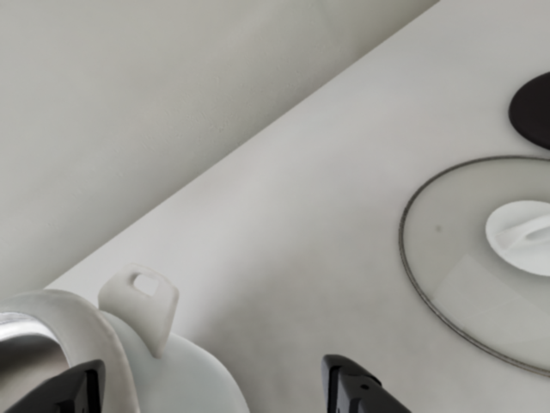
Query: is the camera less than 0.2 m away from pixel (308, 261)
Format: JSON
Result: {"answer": false}
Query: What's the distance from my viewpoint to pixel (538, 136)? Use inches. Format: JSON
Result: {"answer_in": 9.8}
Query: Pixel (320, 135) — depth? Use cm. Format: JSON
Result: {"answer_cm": 36.9}
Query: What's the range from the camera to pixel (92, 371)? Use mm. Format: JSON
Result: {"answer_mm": 62}
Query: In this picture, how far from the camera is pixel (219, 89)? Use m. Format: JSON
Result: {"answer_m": 0.392}
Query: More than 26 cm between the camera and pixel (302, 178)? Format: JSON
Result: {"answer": true}
